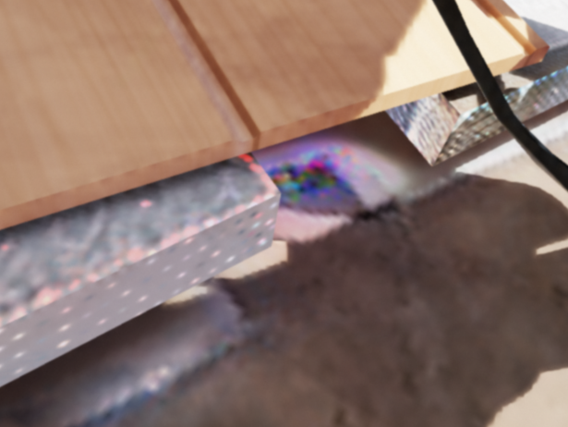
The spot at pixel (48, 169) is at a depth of 15 centimeters.
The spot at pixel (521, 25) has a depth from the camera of 21 centimeters.
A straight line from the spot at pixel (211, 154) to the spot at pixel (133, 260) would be 3 centimeters long.
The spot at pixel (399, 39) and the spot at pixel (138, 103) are 8 centimeters apart.
